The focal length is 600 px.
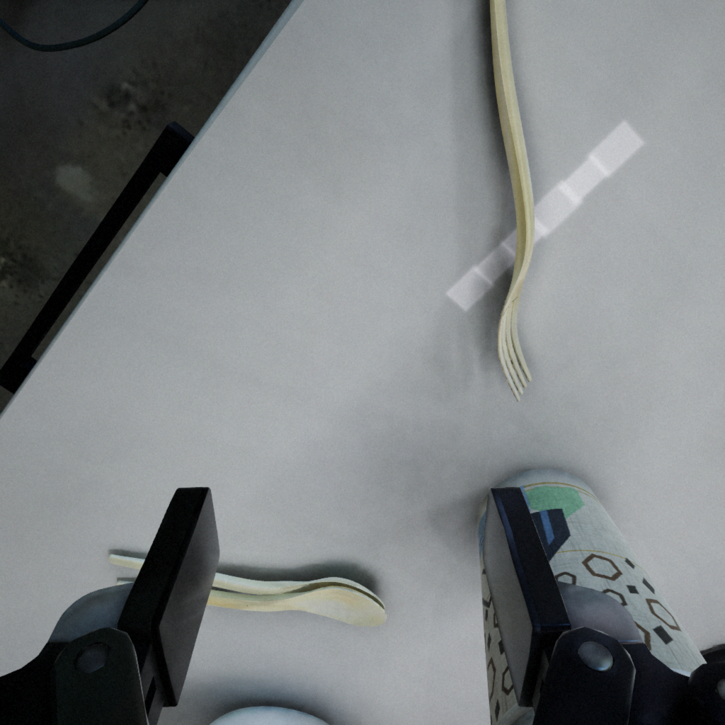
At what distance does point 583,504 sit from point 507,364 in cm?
7.6

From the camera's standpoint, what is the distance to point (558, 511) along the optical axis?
0.257 m

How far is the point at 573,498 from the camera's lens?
0.873ft

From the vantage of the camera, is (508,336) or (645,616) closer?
(645,616)

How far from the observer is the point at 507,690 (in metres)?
0.205

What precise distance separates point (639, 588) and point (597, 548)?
0.068ft

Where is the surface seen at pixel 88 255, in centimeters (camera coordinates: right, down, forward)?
(-16.3, -6.3, 35.8)

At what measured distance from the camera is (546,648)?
0.100m

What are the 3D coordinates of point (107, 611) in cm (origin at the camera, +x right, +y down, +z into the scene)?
(-4.5, 4.4, 10.6)

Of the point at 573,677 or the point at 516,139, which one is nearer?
the point at 573,677

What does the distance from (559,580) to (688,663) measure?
0.046 metres

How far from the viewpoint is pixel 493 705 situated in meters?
0.213

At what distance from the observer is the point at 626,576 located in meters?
0.224

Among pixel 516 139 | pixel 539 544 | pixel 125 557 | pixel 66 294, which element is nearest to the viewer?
pixel 539 544

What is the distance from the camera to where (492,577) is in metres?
0.128

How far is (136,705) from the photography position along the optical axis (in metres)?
0.085

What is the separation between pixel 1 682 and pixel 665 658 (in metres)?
0.185
